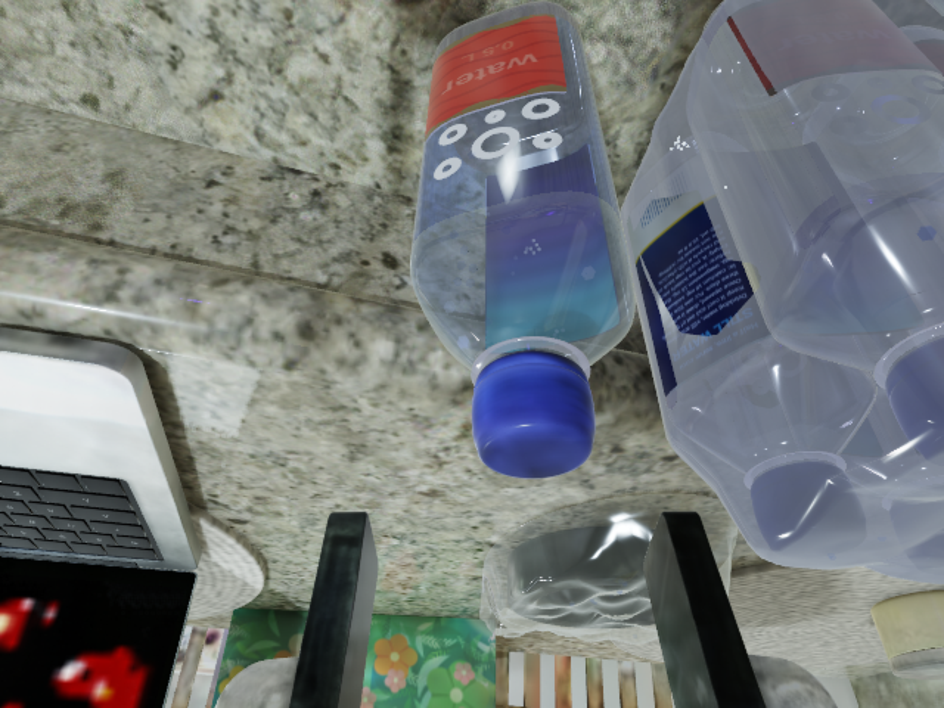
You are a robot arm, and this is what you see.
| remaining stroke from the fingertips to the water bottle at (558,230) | 60 mm |
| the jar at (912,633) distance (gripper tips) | 432 mm |
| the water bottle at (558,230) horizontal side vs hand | right |
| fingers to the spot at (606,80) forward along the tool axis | 196 mm |
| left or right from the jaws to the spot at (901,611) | right |
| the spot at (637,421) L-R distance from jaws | right by 63 mm |
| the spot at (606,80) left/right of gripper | right |
